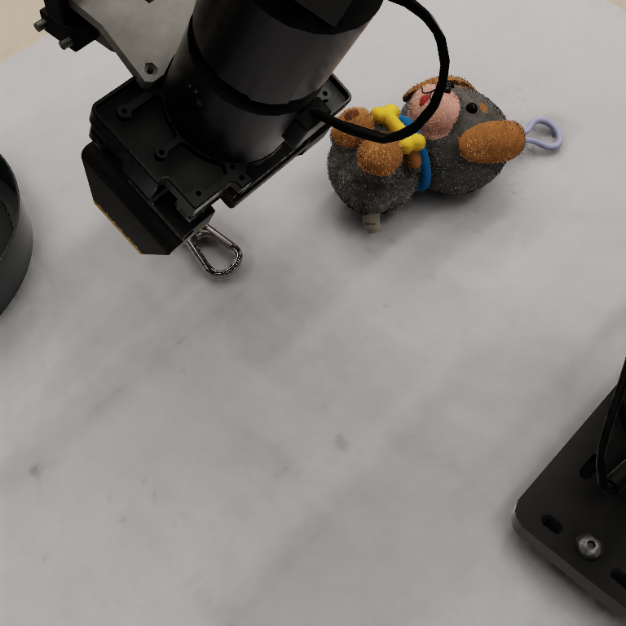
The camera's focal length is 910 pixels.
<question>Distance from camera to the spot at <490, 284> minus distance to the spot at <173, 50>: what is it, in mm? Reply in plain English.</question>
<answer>The range offset of the spot at <490, 284> beyond the spot at <173, 50> is 108 millimetres.</answer>
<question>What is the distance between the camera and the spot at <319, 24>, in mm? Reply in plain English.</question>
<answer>The camera depth at the spot at <319, 24> is 294 millimetres.</answer>
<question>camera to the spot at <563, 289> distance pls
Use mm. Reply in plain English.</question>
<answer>From the lens, the spot at <563, 289> is about 492 millimetres away.</answer>
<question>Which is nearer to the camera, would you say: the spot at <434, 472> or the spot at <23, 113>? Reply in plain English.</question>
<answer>The spot at <434, 472> and the spot at <23, 113> differ in depth, and the closer of them is the spot at <434, 472>.</answer>
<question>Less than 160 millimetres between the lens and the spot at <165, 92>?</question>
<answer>no</answer>
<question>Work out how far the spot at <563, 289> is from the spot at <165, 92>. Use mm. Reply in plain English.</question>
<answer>From the spot at <563, 289> to the spot at <165, 92> it is 241 millimetres.</answer>
